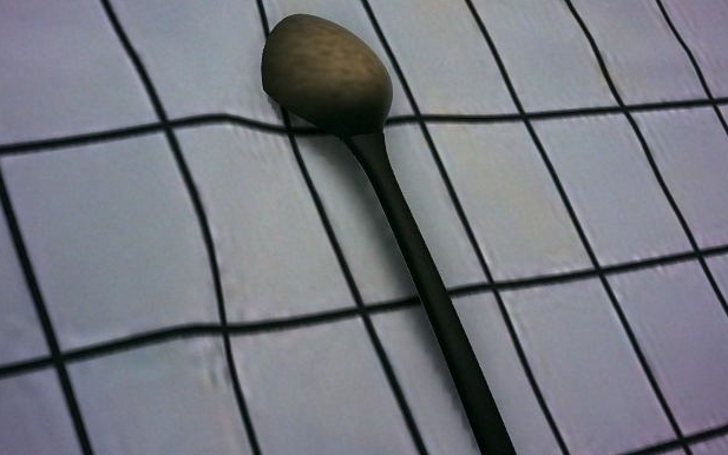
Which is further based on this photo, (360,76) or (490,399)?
(360,76)

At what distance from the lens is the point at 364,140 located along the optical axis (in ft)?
1.048

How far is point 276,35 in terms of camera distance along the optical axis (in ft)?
1.069

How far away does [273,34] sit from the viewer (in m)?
0.327

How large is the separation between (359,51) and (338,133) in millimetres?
23

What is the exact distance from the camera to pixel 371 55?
331 mm

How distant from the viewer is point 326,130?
12.55 inches

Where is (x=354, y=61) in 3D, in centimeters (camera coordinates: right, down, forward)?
(-0.2, -3.9, 32.5)

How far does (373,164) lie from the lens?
31.7cm

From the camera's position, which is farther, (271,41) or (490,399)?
(271,41)

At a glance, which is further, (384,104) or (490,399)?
(384,104)

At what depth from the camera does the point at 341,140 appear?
0.319 metres

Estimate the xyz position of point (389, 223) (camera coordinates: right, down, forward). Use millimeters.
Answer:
(6, -1, 314)

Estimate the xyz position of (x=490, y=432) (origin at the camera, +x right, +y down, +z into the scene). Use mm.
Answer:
(28, 45, 299)

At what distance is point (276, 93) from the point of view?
31.8 cm

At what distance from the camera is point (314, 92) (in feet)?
1.041

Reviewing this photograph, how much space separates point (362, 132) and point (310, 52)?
23 mm

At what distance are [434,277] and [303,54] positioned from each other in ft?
0.201

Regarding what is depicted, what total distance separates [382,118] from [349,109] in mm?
11

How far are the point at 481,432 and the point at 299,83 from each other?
90 millimetres
